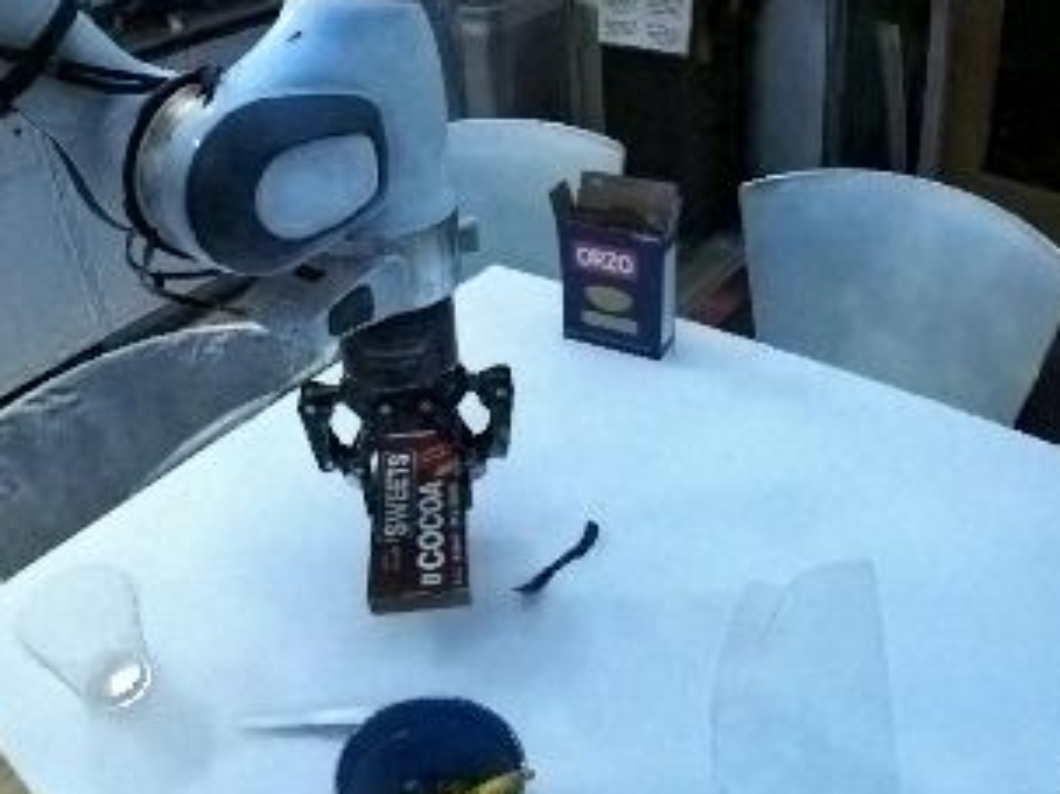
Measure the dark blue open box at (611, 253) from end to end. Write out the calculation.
Physical size ≈ 17.5 cm
Endpoints: (607, 349), (616, 175)
Apparent size = √((616 - 607)² + (349 - 175)²) = 174 px
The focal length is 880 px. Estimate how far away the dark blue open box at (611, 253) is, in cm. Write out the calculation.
Depth = focal length · physical size / apparent size = 880 · 17.5 / 174 = 88.5 cm
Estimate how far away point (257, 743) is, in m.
0.543
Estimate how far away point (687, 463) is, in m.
0.719
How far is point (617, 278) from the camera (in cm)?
82.6
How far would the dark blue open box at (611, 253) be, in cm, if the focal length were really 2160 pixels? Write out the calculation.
Depth = focal length · physical size / apparent size = 2160 · 17.5 / 174 = 217.2 cm
